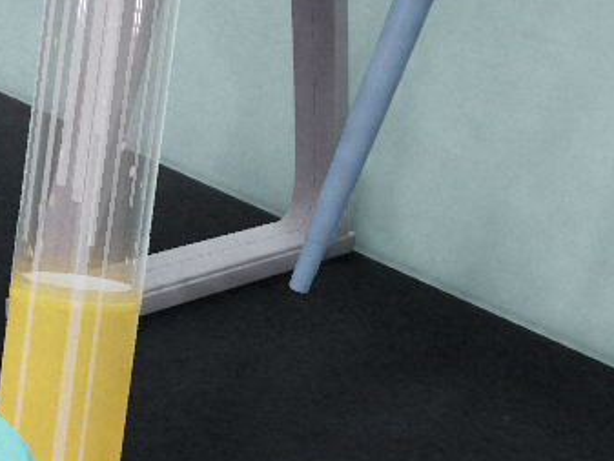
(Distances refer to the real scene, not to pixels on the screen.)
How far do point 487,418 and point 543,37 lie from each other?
14.6 cm

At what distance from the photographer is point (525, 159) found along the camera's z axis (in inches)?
17.14

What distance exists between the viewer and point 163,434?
327 mm

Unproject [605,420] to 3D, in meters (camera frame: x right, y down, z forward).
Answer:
(0.099, 0.064, 0.382)

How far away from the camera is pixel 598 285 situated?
16.75 inches

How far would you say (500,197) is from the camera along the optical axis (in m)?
0.45

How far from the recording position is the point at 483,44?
43.8 cm

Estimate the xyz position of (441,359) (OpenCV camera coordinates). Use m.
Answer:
(0.048, 0.047, 0.405)

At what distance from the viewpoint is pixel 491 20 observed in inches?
17.08

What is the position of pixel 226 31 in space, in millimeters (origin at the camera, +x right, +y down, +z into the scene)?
(-40, -96, 525)

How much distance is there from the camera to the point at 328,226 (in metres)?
0.28

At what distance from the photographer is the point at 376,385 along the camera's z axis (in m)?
0.38

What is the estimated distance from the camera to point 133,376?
14.05 inches
